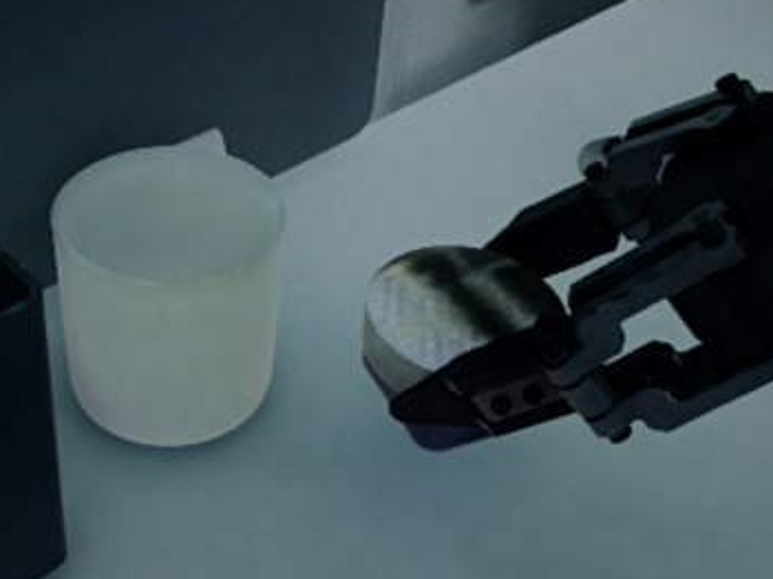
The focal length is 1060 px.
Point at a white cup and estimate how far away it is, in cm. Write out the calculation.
Pixel: (184, 219)
Edges: (168, 146), (168, 446)
Size in pixels = 446 - 146 = 300 px
Actual size: about 10.8 cm
Distance from the camera = focal length * actual size / size in pixels = 1060 * 10.8 / 300 = 38.2 cm
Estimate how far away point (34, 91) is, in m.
0.374
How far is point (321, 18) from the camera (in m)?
0.466
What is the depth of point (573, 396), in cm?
25.4
